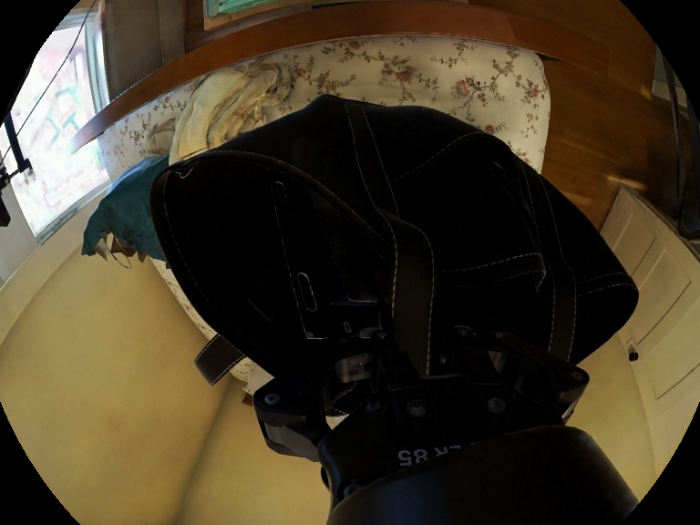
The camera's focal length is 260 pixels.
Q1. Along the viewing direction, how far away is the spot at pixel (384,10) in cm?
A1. It's about 26.6 cm away.

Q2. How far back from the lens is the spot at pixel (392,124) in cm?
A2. That's 25.5 cm.

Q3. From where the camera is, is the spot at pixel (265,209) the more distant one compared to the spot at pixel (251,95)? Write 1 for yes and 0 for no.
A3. 0

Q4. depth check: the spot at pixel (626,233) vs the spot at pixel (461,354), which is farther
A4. The spot at pixel (626,233), I'd say.

